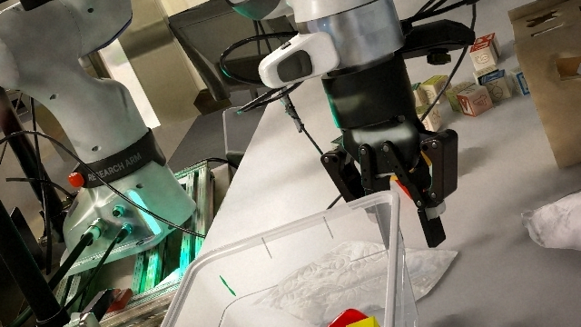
* **depth to the spot at 375,18:** 0.88m
* **depth to the letter block at 498,51:** 1.52m
* **depth to the spot at 518,219:** 1.01m
* **depth to the spot at 396,172:** 0.92m
* **depth to the spot at 229,178:** 1.82m
* **depth to the spot at 514,161:** 1.15m
